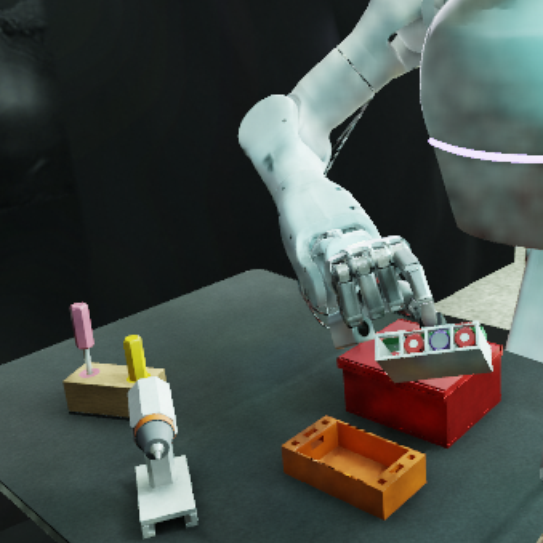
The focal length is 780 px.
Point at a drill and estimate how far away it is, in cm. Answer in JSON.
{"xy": [170, 498], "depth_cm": 80.0}
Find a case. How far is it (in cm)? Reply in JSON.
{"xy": [329, 454], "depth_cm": 88.9}
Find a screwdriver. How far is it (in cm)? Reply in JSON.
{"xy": [132, 346], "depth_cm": 96.7}
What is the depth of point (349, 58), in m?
1.144
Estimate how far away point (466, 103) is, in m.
0.960
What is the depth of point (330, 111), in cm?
116.2
